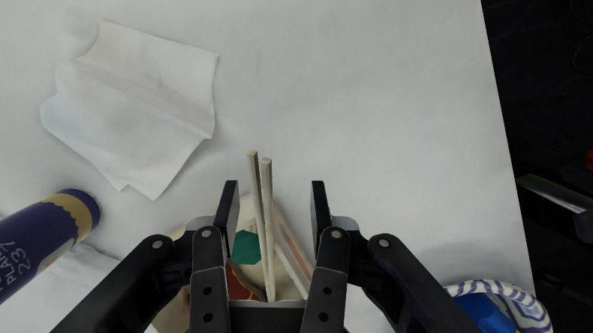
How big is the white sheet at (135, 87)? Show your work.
Real size ≈ 14.2 cm
Opposite edges: (108, 180), (151, 35)
Apparent size = √((151 - 108)² + (180 - 35)²) = 151 px
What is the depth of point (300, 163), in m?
0.27
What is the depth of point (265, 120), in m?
0.27
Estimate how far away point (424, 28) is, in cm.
24.8
